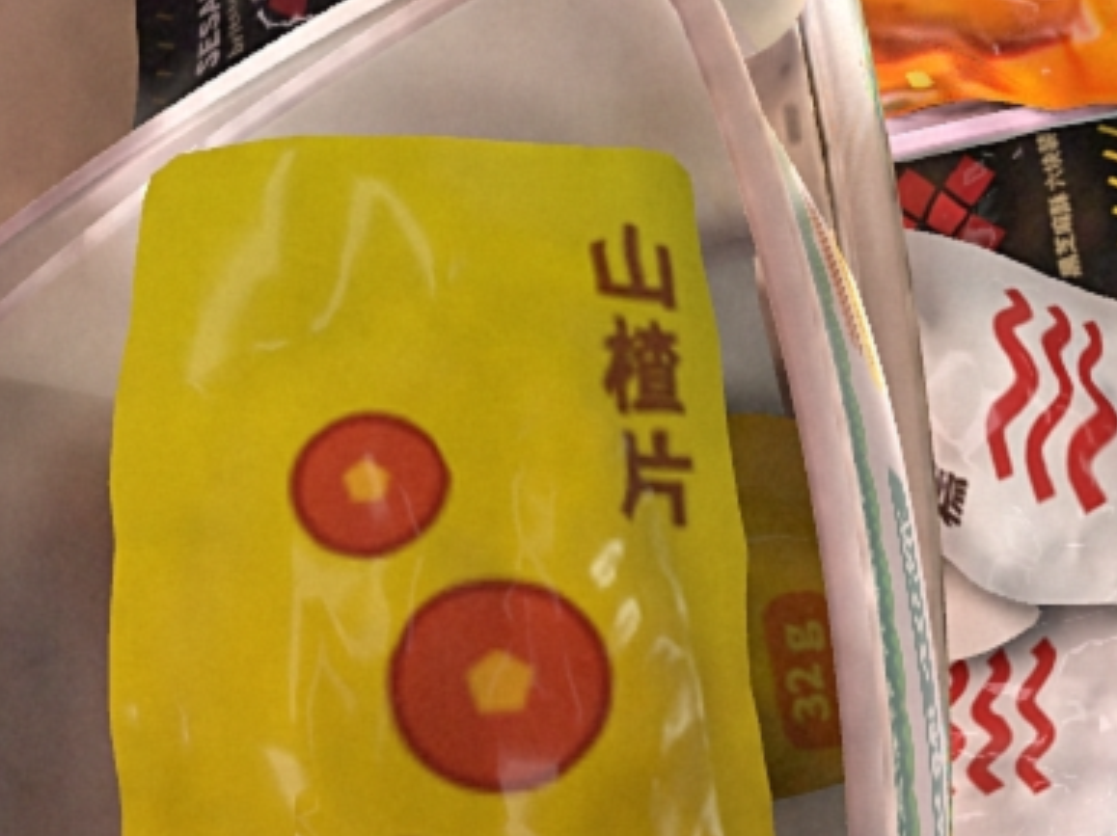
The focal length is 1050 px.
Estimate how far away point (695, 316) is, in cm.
13.2
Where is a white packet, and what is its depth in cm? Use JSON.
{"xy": [1057, 510], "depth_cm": 27.9}
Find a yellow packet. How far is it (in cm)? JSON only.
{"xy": [476, 571], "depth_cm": 11.6}
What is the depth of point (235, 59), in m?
0.267
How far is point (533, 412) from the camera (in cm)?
12.3
